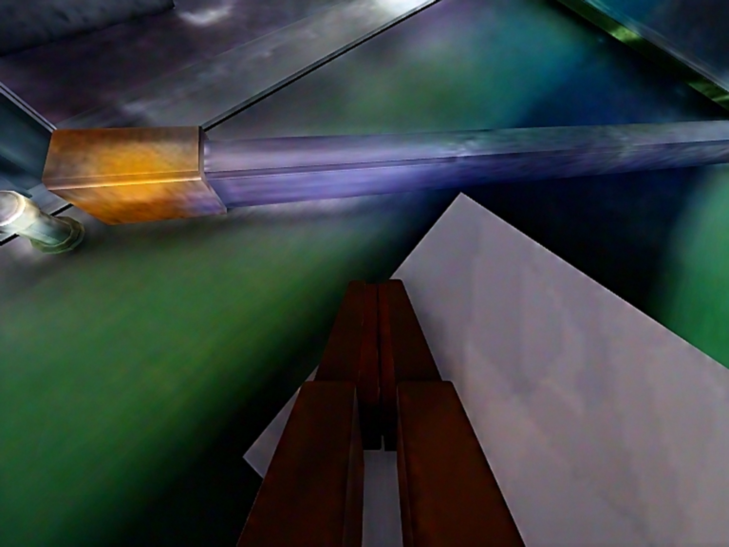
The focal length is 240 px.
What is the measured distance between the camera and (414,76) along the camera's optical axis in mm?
179

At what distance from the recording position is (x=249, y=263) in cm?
11.7

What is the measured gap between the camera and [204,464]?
0.090 m

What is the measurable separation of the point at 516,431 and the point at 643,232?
0.624 ft

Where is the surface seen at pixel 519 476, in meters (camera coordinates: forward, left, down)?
(0.062, -0.040, 0.053)

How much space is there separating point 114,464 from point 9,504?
0.030m

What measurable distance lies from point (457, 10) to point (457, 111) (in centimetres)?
12.9

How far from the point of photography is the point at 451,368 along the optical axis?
0.070 metres

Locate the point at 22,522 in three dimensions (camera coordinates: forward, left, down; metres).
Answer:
(0.079, 0.114, 0.083)

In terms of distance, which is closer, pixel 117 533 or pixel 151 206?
pixel 117 533

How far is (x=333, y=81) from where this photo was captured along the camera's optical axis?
6.49 inches

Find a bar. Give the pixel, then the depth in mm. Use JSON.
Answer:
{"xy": [212, 168], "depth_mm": 103}

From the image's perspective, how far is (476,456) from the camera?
22mm

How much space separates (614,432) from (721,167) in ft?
0.964

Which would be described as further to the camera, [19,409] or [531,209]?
[531,209]

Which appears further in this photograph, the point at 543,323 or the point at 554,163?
the point at 554,163

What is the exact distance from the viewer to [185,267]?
0.112 meters

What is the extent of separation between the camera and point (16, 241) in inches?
4.14
